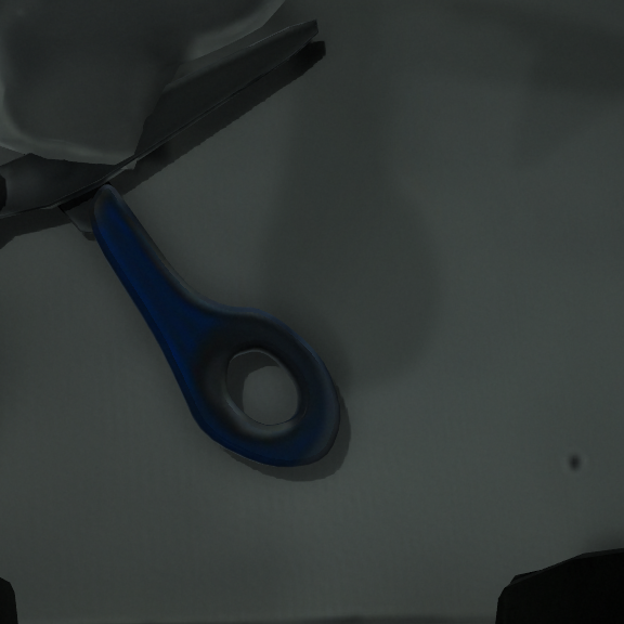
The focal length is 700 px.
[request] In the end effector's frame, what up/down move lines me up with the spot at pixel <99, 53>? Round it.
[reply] 7 cm up.
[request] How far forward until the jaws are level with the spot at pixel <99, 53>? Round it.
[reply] 13 cm.
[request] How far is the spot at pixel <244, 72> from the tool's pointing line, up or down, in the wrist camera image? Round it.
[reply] 7 cm up.
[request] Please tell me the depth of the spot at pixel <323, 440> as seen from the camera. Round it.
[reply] 18 cm.
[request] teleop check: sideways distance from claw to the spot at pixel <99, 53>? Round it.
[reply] 4 cm left.
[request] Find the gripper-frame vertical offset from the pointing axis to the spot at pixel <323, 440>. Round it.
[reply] 3 cm down.
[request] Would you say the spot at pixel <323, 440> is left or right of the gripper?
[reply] Right.
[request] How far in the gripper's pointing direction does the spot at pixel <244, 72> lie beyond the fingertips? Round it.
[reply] 14 cm.
